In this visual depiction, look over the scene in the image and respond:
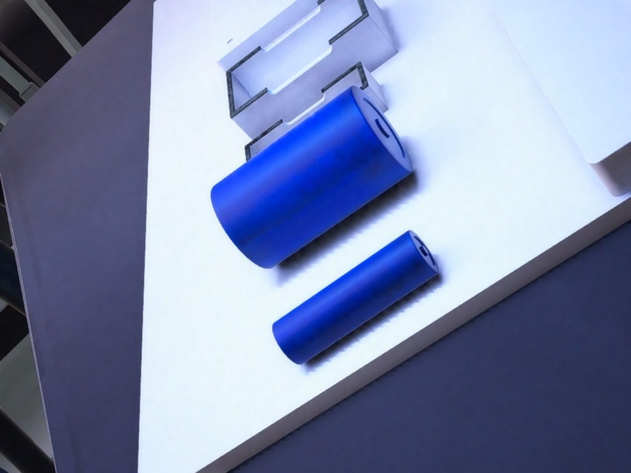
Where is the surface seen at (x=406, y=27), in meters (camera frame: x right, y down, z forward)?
(0.035, -0.081, 0.401)

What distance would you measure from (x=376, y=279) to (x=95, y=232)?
0.228 metres

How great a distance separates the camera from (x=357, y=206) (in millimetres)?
331

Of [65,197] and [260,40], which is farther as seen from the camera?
[65,197]

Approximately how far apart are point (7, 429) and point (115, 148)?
1.034 feet

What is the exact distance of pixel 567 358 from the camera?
0.254 meters

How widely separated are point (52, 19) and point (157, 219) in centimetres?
112.8

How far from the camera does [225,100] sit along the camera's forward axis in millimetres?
465

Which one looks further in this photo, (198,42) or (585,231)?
(198,42)

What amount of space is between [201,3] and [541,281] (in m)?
0.346

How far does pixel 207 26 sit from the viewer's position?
54.1 centimetres

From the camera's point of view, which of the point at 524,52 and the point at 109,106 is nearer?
the point at 524,52

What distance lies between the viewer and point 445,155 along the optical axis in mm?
330

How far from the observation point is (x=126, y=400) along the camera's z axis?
0.372 m

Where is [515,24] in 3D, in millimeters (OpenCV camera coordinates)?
(63, -67, 327)

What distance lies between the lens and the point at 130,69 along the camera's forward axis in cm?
59.4

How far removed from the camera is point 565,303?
0.266 m
